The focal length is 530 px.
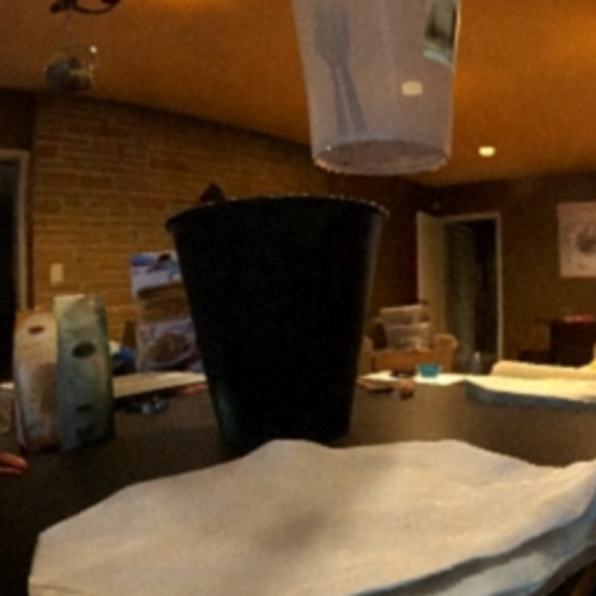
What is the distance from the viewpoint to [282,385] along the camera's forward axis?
0.57 metres

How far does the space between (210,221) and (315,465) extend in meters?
0.28

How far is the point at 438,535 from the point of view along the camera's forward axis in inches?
10.41

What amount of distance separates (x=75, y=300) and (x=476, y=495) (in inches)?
21.35

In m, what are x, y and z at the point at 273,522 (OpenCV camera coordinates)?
(-0.017, 0.138, 0.307)

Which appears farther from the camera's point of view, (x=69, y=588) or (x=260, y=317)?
(x=260, y=317)

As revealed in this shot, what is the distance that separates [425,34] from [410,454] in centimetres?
44.1

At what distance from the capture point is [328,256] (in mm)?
563

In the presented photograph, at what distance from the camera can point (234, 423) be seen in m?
0.60

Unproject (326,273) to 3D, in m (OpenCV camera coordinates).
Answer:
(0.030, -0.026, 0.565)

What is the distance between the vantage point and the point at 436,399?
84.2cm

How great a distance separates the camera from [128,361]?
125.3 centimetres

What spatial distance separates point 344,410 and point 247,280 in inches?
7.73

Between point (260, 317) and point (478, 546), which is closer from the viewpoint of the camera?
point (478, 546)

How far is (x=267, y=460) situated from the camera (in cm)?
42.4

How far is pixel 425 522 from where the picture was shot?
0.29m

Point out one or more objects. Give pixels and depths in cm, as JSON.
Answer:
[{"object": "translucent plastic bin", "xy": [377, 58], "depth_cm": 52.1}, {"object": "white cloth", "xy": [363, 594], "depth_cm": 19.5}, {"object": "black bin", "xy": [304, 278], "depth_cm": 55.6}]
